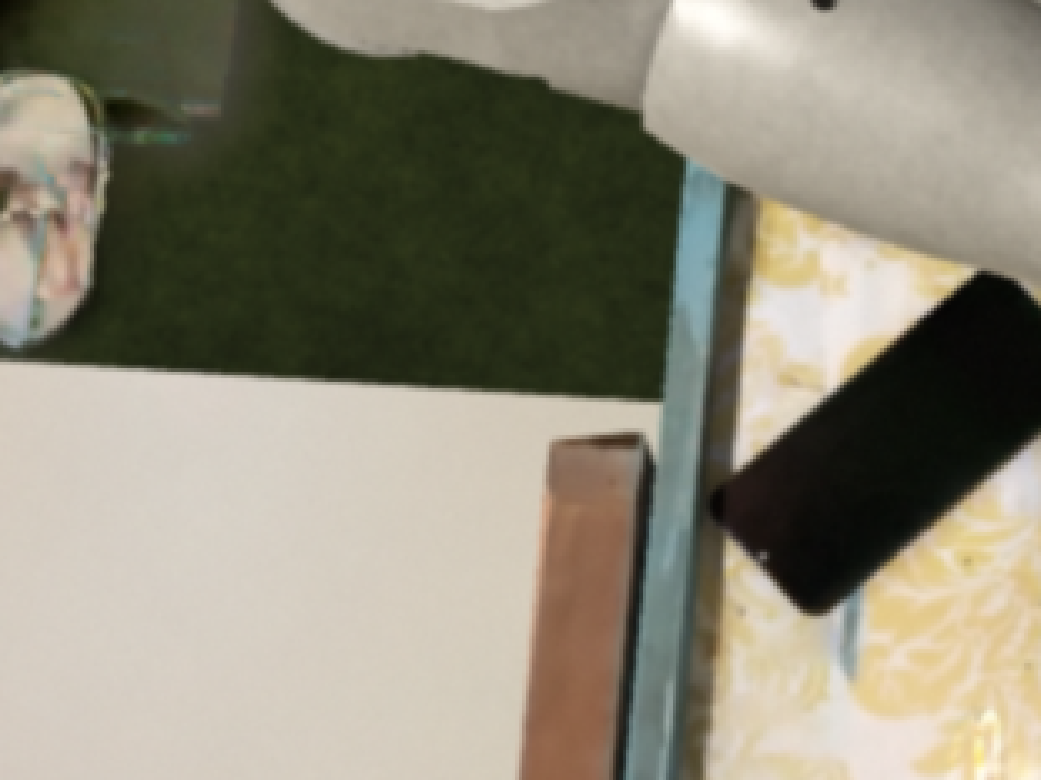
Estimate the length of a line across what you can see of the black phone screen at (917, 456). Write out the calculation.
Real size ≈ 7.4 cm
Edges: (850, 375), (958, 505)
Apparent size = √((958 - 850)² + (505 - 375)²) = 169 px
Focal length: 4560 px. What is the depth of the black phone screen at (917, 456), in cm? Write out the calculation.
Distance = focal length × real size / apparent size = 4560 × 7.4 / 169 = 199.7 cm
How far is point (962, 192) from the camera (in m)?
1.596
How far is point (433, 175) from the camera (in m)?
2.652
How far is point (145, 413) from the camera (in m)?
2.445
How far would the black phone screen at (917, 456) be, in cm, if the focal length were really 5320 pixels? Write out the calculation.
Distance = focal length × real size / apparent size = 5320 × 7.4 / 169 = 232.9 cm
